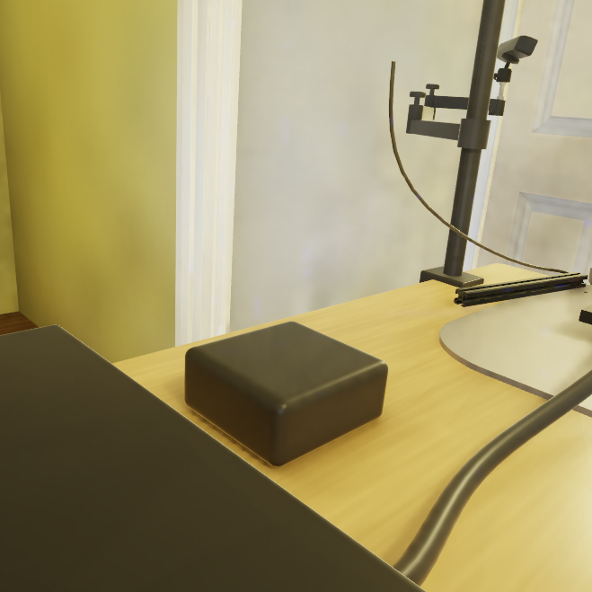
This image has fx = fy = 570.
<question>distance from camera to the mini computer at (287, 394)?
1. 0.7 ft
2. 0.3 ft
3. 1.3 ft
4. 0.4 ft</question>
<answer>3.</answer>
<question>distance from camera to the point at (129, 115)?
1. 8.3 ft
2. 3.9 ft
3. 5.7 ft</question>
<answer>3.</answer>
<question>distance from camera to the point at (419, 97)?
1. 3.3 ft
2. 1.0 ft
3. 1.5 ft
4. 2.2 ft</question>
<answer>1.</answer>
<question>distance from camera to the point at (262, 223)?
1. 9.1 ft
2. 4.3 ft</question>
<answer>2.</answer>
